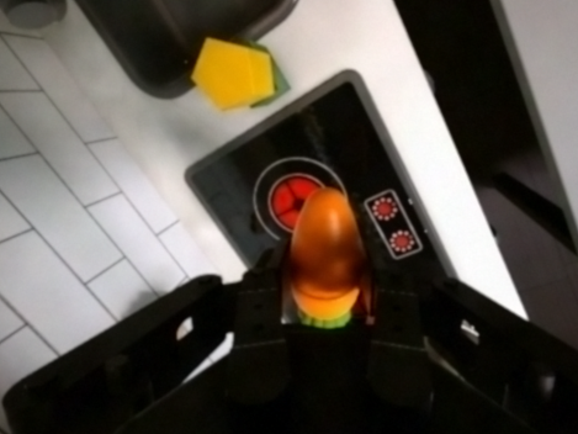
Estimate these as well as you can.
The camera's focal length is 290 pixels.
Q: The yellow block at column 222, row 64 less wide than 5 in? (yes/no)
A: Yes.
Q: What's the depth of the yellow block at column 222, row 64 in this frame in inches? Number only.
A: 6.6
Q: Estimate the camera's range to the orange carrot at column 328, row 232. In inches, please. Number only.
A: 4.6
